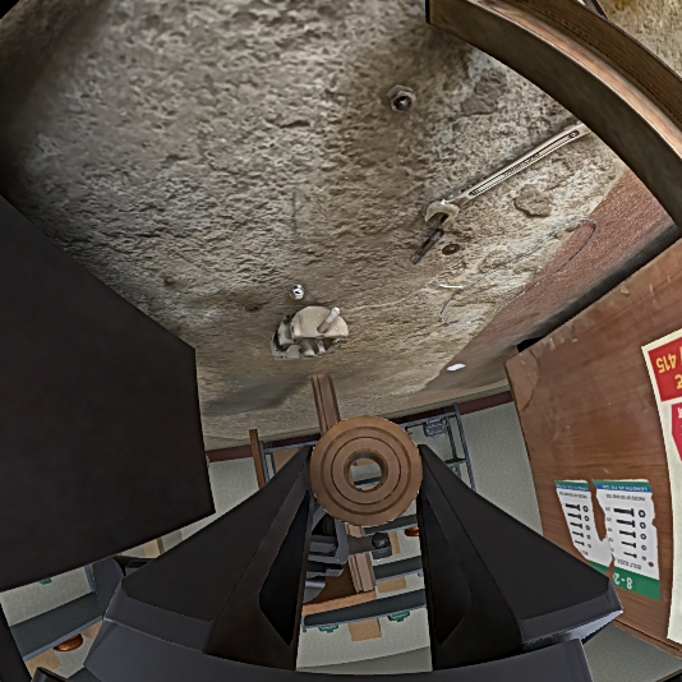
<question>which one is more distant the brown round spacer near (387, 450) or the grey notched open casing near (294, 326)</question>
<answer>The more distant is the grey notched open casing.</answer>
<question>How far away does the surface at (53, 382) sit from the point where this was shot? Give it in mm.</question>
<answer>It's roughly 154 mm from the lens.</answer>
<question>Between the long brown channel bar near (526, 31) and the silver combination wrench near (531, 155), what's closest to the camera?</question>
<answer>The closer one is the long brown channel bar.</answer>
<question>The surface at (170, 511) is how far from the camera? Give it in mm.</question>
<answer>I'd say 252 mm.</answer>
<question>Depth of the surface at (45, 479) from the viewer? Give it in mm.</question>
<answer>It's about 126 mm away.</answer>
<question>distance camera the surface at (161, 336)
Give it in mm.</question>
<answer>The depth is 320 mm.</answer>
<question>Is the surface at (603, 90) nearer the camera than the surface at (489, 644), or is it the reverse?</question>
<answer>Pretty sure it's the surface at (489, 644).</answer>
